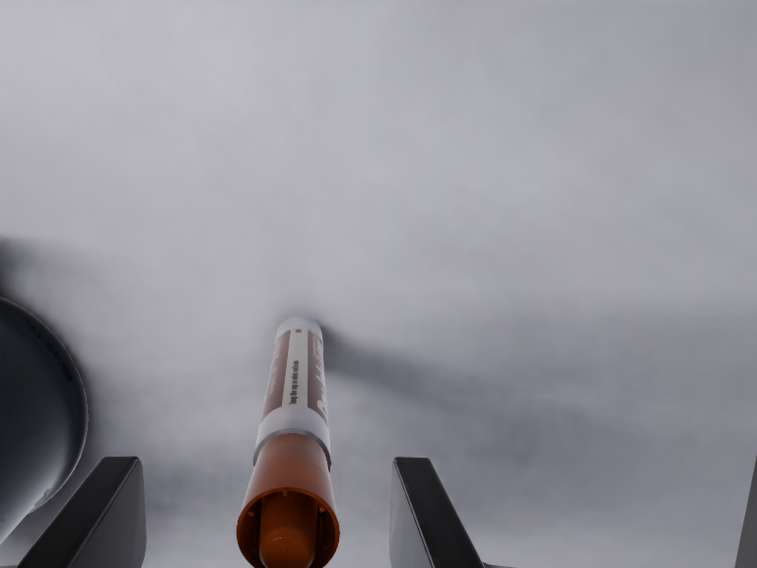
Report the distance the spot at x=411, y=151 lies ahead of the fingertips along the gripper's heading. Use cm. Counting only the direction the gripper points, the spot at x=411, y=151 is ahead of the jaw tips by 10.2 cm.
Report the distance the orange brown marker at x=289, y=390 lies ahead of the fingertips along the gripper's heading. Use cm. Counting only the direction the gripper points, the orange brown marker at x=289, y=390 is ahead of the jaw tips by 3.0 cm.
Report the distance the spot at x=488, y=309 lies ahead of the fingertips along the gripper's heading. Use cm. Counting only the direction the gripper points, the spot at x=488, y=309 is ahead of the jaw tips by 10.2 cm.
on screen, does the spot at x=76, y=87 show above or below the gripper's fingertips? In the camera image, the spot at x=76, y=87 is above the gripper's fingertips.
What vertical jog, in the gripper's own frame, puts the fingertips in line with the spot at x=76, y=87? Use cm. The gripper's vertical error to the spot at x=76, y=87, expressed in its own frame, is 9.6 cm up.
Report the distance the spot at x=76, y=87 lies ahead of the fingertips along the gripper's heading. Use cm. Counting only the direction the gripper points, the spot at x=76, y=87 is ahead of the jaw tips by 10.3 cm.
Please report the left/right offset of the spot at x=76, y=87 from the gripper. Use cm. The lateral offset of the spot at x=76, y=87 from the gripper fingertips is 7.5 cm left.
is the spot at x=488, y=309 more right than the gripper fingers yes
